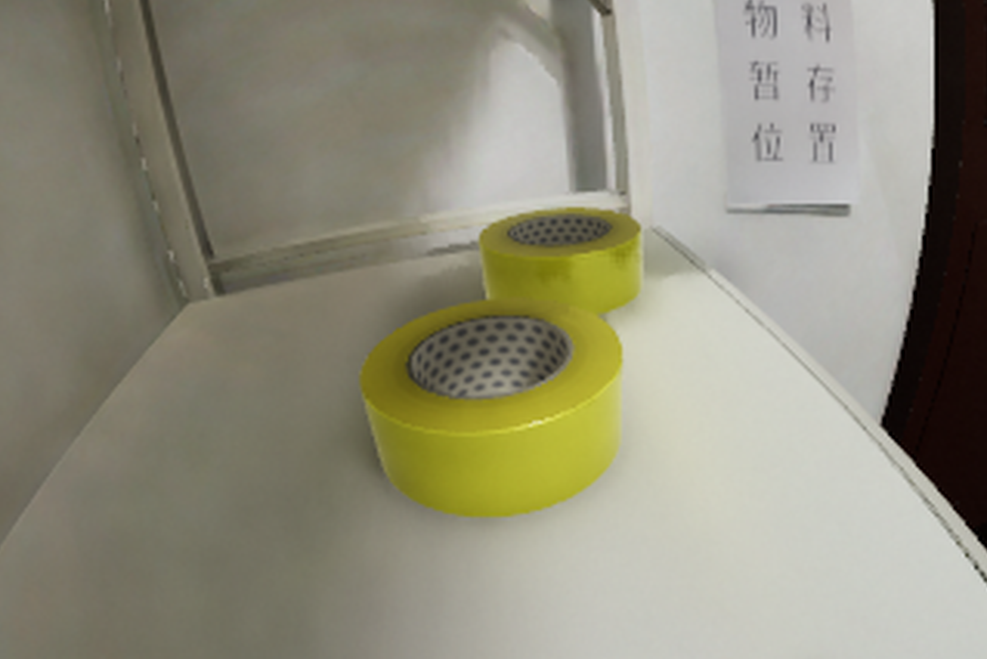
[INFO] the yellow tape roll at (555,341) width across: 113 millimeters.
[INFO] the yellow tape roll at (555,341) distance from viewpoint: 288 millimeters.
